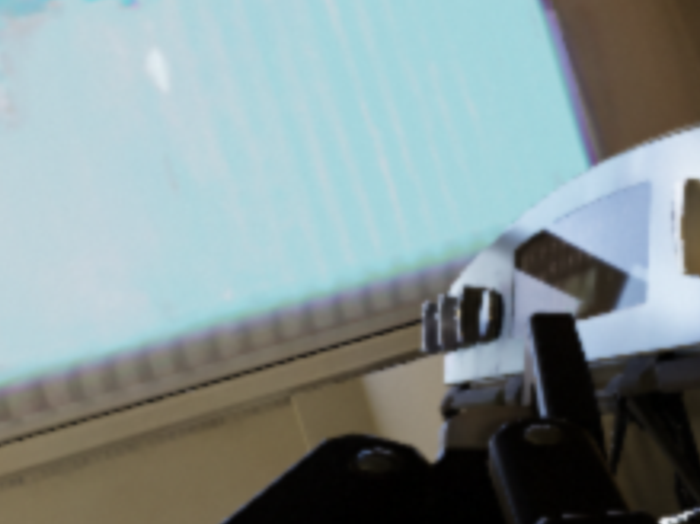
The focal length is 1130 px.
- camera depth of the spot at <471, 474>: 12.6 cm
- closest to lens, the spot at <433, 314> or the spot at <557, 228>: The spot at <557, 228>
- camera range to the spot at <215, 503>: 183.8 cm
- camera depth of the spot at <676, 282>: 66.8 cm
- the spot at <458, 500> depth value: 12.1 cm
